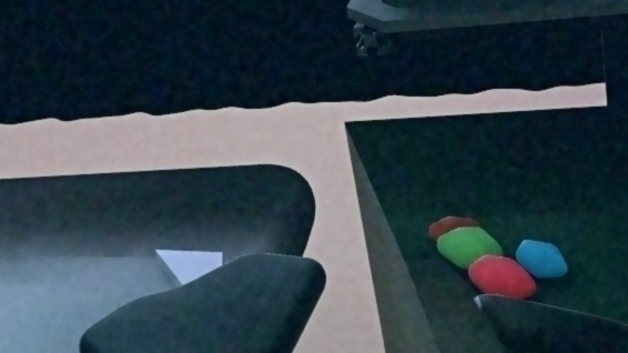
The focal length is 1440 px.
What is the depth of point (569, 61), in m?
2.01
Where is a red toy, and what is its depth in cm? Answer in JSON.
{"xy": [512, 278], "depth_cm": 99.5}
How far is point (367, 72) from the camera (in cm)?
208.7
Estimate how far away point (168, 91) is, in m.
2.19
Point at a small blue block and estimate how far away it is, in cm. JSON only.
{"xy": [545, 259], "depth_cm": 101.8}
